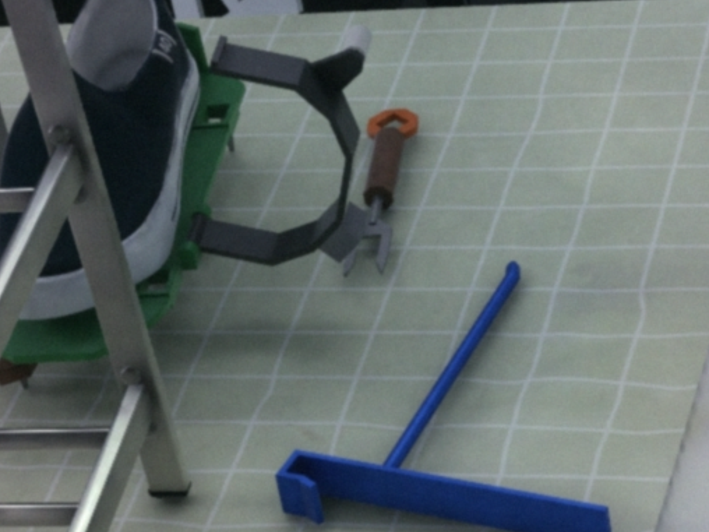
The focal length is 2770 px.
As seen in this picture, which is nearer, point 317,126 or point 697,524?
point 697,524

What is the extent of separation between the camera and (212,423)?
1.456 m

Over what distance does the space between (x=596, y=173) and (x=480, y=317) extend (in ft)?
0.507

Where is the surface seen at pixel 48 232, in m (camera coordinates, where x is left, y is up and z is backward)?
(0.138, 0.015, -1.246)

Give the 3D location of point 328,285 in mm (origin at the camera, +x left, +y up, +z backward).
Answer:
(14, -11, -1540)

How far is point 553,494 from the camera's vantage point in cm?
136.1

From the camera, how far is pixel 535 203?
1570 mm

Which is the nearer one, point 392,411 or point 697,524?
point 697,524

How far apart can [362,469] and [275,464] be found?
2.71 inches

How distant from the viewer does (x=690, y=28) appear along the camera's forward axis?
5.558 feet

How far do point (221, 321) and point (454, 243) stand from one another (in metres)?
0.138

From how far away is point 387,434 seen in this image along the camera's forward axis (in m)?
1.422

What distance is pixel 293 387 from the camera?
57.84 inches

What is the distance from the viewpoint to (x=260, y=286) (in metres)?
1.550

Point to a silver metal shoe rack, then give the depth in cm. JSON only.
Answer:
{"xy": [74, 162], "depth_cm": 128.1}

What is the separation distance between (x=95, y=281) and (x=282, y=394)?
171mm

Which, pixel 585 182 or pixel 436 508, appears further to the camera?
pixel 585 182

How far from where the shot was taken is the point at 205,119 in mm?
1625

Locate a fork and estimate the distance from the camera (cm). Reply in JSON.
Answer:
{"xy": [378, 189], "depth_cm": 158.1}
